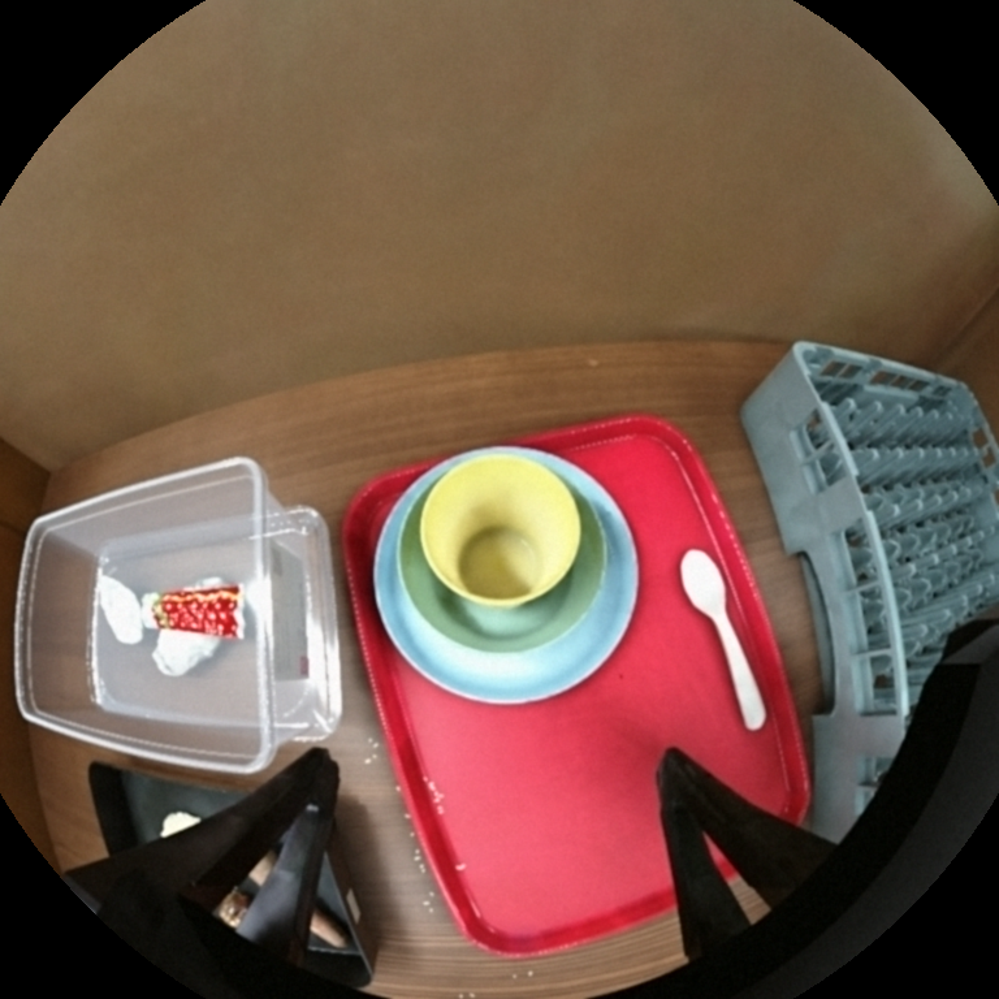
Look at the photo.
is the yellow cup thinner than 200 mm across
(Y/N)
Answer:
Y.
Between the grey dishwasher rack and the yellow cup, which is further from where the shot was taken?
Answer:
grey dishwasher rack
